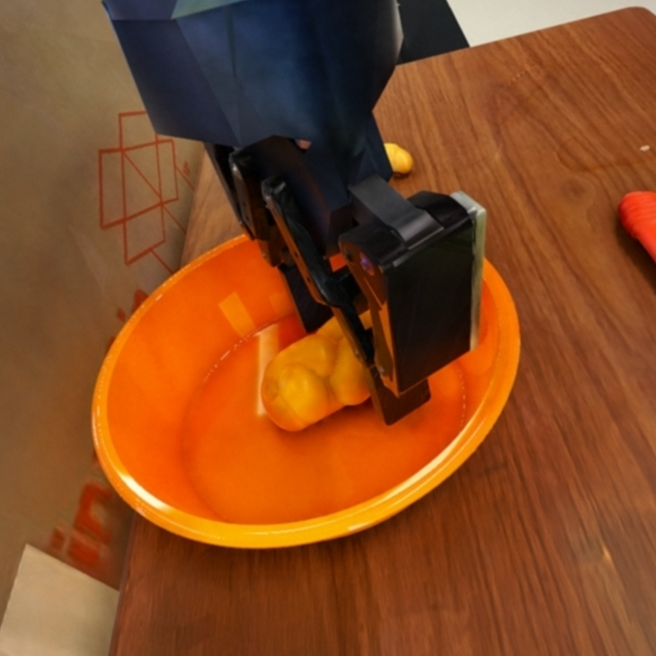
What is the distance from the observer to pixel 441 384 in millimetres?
254

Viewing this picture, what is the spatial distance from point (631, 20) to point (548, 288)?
28.9 cm

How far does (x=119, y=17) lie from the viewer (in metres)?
0.144

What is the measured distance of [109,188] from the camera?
352mm

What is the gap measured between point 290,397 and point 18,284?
0.125 meters

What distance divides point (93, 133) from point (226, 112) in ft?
0.802

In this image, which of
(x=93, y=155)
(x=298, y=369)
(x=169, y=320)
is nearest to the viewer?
(x=298, y=369)

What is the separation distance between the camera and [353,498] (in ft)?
0.744

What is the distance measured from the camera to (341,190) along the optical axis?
0.160m

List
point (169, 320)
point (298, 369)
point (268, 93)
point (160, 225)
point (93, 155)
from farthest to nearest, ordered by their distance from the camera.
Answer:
point (160, 225) → point (93, 155) → point (169, 320) → point (298, 369) → point (268, 93)

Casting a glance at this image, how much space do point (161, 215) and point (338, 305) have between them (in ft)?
0.797

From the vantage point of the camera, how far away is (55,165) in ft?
1.025

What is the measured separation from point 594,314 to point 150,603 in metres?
0.209

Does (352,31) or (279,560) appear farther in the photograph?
(279,560)

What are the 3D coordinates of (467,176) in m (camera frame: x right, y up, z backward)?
(0.081, 0.087, -0.356)

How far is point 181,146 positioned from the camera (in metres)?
0.463

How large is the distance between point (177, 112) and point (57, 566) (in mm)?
167

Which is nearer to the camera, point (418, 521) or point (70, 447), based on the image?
point (418, 521)

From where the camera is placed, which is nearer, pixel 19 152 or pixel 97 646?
pixel 97 646

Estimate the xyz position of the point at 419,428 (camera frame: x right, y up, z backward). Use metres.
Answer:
(0.036, -0.039, -0.241)

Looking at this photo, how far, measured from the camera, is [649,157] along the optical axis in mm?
330

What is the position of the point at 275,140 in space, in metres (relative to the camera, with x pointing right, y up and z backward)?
(-0.014, 0.051, -0.170)

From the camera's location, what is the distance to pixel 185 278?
0.917 ft
